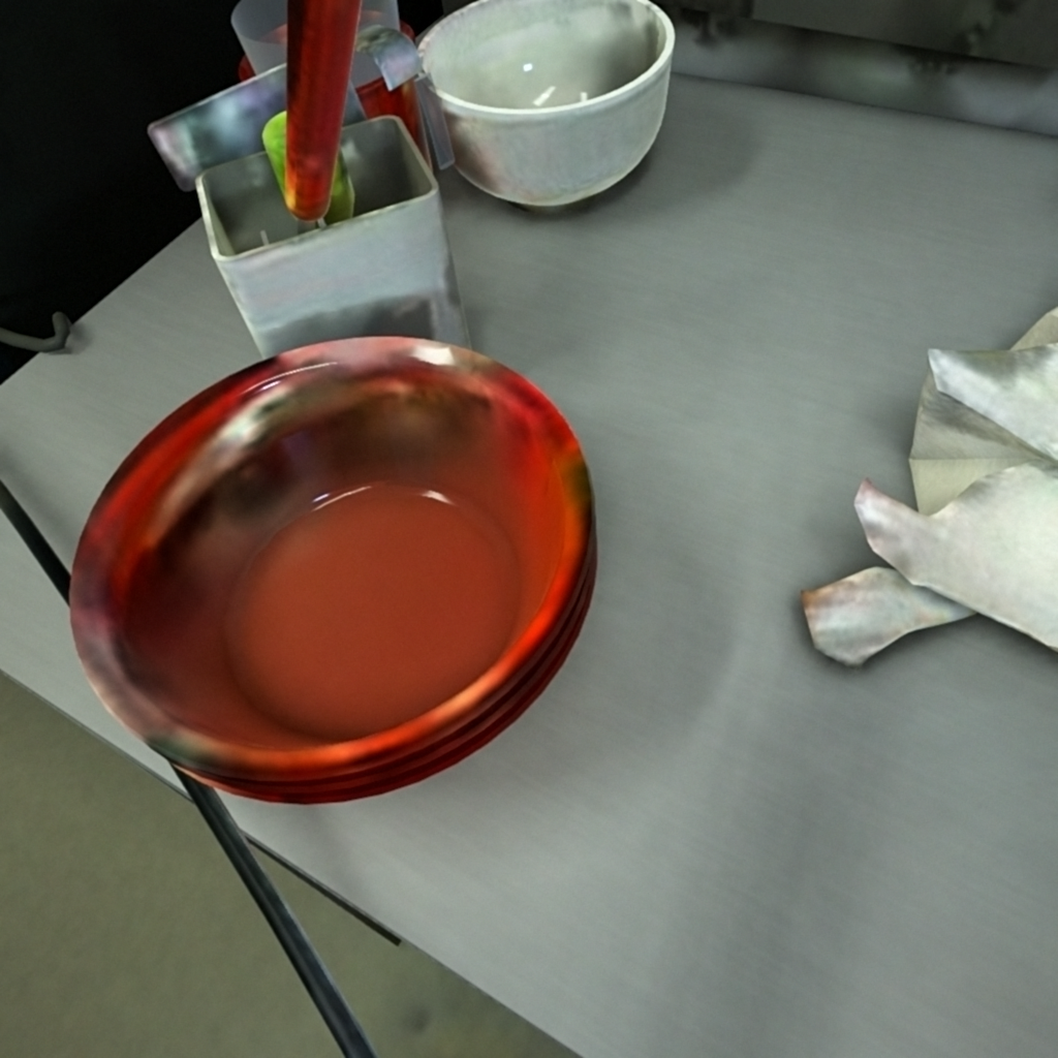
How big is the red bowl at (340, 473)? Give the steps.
Physical size ≈ 15.6 cm
Opposite edges: (80, 662), (584, 454)
Size in pixels = √((584 − 80)² + (662 − 454)²) = 545 px
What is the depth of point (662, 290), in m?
0.403
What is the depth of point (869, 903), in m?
0.242
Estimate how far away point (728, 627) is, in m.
0.297
